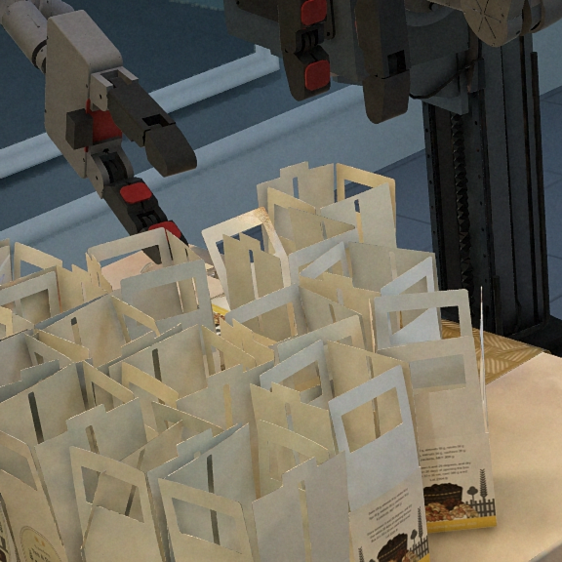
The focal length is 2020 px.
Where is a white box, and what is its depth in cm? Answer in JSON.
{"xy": [464, 482], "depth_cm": 189.7}
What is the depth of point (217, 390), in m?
1.785
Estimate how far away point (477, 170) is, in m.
2.829
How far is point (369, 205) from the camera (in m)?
2.195
